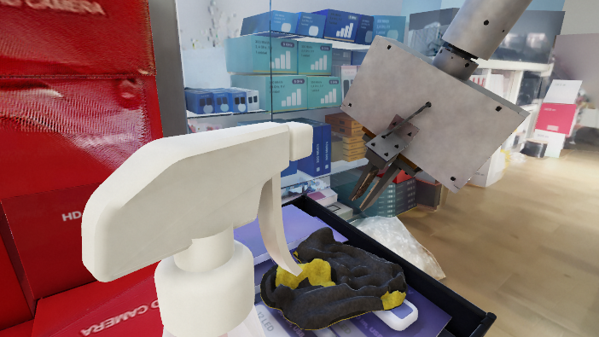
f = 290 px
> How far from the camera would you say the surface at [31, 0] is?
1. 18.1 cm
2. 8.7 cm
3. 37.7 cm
1.
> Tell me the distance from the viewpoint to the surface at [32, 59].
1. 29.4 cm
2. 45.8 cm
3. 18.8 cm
3.
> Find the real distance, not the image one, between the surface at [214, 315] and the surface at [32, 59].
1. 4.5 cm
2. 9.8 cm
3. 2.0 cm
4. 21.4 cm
4.
